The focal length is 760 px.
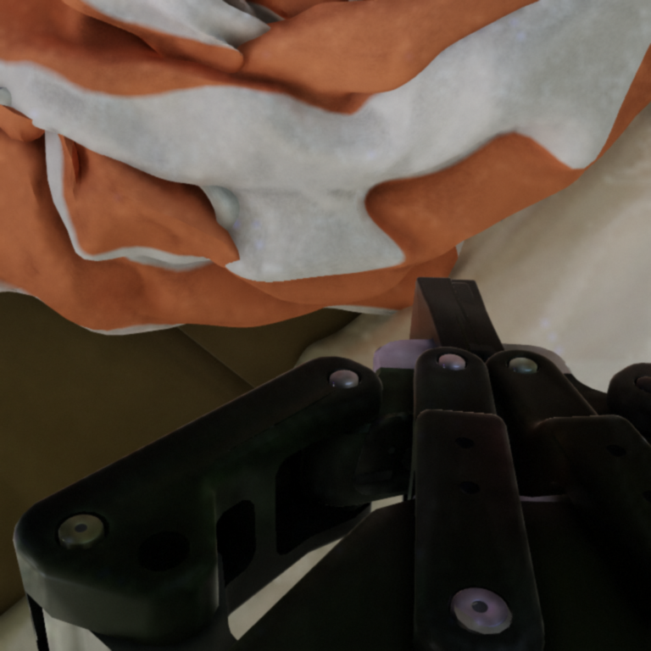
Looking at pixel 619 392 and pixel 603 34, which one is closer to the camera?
pixel 619 392

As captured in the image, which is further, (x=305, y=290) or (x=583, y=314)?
(x=305, y=290)

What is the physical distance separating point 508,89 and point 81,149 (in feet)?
0.713

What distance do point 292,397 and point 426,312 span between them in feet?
0.157

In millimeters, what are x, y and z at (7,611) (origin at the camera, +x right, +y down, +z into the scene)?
(-317, 285, 757)

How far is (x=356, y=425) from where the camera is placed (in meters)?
0.115

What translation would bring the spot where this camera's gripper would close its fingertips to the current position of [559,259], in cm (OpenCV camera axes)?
(11.3, -3.8, 28.3)

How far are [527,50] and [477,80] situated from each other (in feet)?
0.078

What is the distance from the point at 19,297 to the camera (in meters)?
0.580

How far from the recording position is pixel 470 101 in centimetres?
33.7

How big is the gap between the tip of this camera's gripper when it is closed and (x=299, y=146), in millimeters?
209

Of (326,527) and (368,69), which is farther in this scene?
(368,69)

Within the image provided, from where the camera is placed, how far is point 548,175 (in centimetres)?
41.3

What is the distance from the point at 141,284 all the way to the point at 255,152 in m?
0.165

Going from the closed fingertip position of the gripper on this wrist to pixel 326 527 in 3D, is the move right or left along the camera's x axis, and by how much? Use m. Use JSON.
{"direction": "left", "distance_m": 0.026}

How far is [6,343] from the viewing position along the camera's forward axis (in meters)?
0.598

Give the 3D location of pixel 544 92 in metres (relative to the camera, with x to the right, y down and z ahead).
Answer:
(0.098, -0.104, 0.341)

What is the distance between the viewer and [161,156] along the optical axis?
37.9 cm

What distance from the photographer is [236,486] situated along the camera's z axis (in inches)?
3.95

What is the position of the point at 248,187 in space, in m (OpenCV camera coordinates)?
(-0.039, -0.071, 0.390)

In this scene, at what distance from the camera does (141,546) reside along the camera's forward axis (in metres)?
0.084

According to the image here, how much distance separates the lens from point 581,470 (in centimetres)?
9.4

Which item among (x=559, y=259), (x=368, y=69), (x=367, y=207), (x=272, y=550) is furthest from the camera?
(x=559, y=259)

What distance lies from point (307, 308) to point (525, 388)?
0.410 metres

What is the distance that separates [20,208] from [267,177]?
152mm

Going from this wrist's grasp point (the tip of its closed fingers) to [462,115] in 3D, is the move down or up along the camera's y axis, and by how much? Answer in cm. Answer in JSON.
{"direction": "up", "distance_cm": 9.3}

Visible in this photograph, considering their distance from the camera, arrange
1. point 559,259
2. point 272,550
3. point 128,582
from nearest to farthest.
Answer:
point 128,582 → point 272,550 → point 559,259
